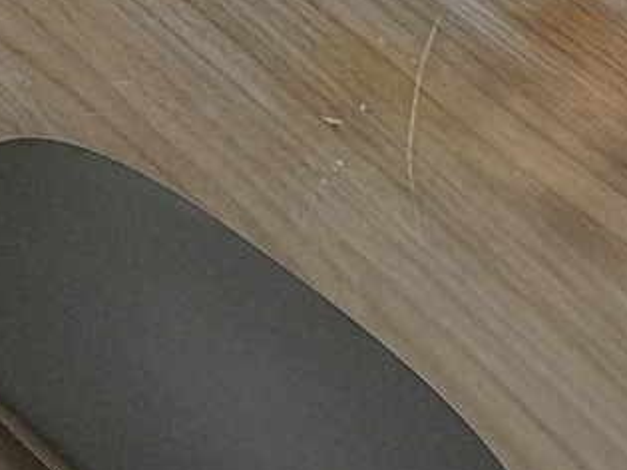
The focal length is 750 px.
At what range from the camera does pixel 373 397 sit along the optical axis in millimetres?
162

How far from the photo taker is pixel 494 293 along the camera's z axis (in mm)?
224

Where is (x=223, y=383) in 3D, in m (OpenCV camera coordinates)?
(-0.019, 0.030, 0.153)

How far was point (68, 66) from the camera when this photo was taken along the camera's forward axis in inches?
8.85

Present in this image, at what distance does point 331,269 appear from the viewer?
21.5cm

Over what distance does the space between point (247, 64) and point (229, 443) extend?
134 millimetres

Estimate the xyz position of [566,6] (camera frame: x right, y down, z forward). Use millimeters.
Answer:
(91, -85, 287)

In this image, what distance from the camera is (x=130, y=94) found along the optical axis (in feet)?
0.740

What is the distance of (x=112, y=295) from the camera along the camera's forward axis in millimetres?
156

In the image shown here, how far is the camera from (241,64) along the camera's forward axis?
24.1cm

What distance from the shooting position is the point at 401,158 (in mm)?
238

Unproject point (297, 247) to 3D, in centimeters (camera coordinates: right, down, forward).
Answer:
(-0.6, 0.3, 21.5)

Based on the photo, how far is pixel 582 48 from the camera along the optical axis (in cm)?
27.9
